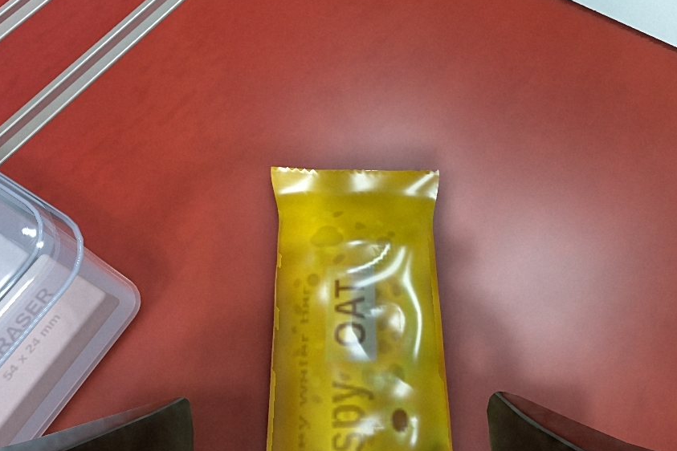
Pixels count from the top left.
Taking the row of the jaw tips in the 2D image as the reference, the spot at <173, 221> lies above it.
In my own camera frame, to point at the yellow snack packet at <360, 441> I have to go down.
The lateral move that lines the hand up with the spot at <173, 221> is 0.06 m left.
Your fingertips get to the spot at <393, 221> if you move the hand 0.01 m right, 0.03 m up and 0.05 m forward.
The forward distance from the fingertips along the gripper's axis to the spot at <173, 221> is 0.07 m.
